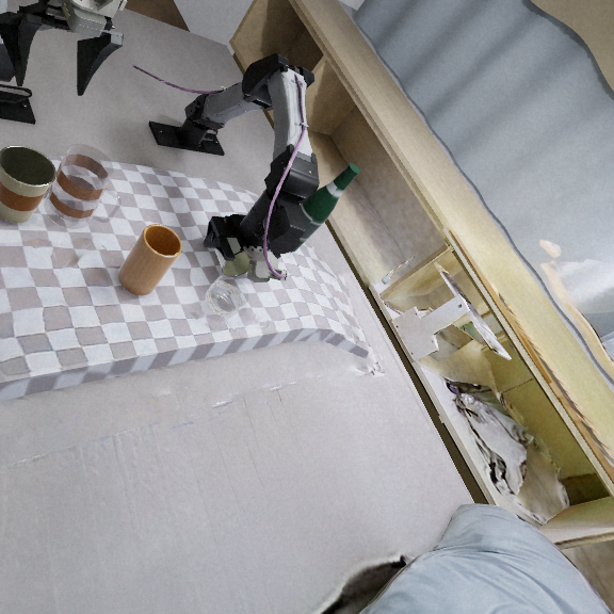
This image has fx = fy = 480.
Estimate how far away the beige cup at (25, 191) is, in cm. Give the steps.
Actual size ≈ 12.3 cm
Edges: (23, 222), (28, 147)
Apparent size = sqrt((28 - 23)^2 + (222 - 147)^2) = 75 px
Distance = focal length * actual size / apparent size = 480 * 12.3 / 75 = 78.7 cm
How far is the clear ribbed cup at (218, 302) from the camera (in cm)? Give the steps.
Actual size ≈ 9.5 cm
Edges: (206, 315), (241, 281)
Apparent size = sqrt((241 - 206)^2 + (315 - 281)^2) = 49 px
Distance = focal length * actual size / apparent size = 480 * 9.5 / 49 = 93.1 cm
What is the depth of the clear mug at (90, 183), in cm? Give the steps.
Actual size ≈ 14.5 cm
Edges: (72, 229), (103, 152)
Apparent size = sqrt((103 - 72)^2 + (229 - 152)^2) = 83 px
Distance = focal length * actual size / apparent size = 480 * 14.5 / 83 = 83.9 cm
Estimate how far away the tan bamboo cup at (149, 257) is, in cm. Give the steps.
Actual size ≈ 13.7 cm
Edges: (126, 290), (170, 229)
Apparent size = sqrt((170 - 126)^2 + (290 - 229)^2) = 75 px
Distance = focal length * actual size / apparent size = 480 * 13.7 / 75 = 87.7 cm
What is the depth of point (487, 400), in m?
1.300
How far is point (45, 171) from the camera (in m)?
0.787
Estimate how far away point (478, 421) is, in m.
1.248
